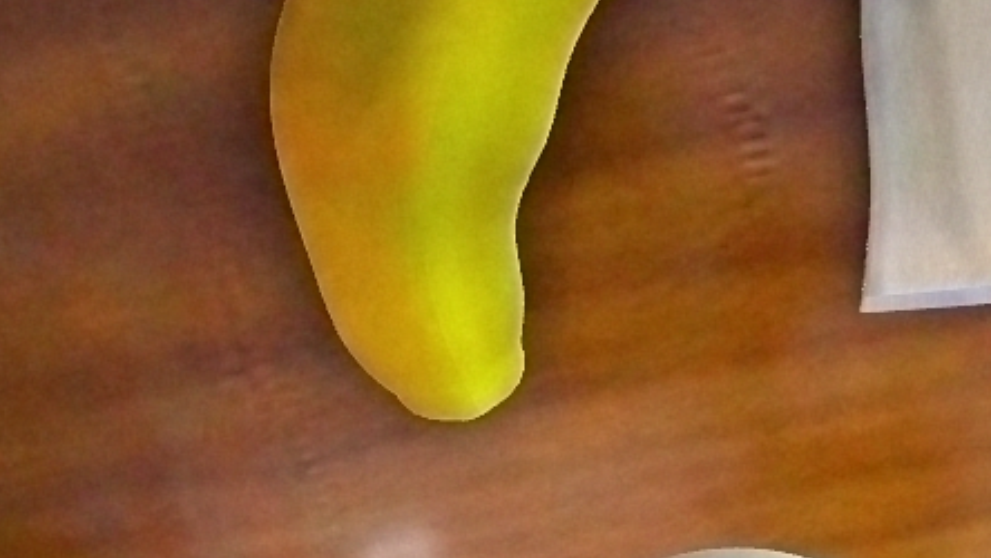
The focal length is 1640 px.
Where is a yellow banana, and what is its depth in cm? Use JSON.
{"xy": [393, 81], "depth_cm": 16.0}
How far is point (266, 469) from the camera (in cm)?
20.6
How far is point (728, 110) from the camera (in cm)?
19.3
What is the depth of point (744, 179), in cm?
19.6
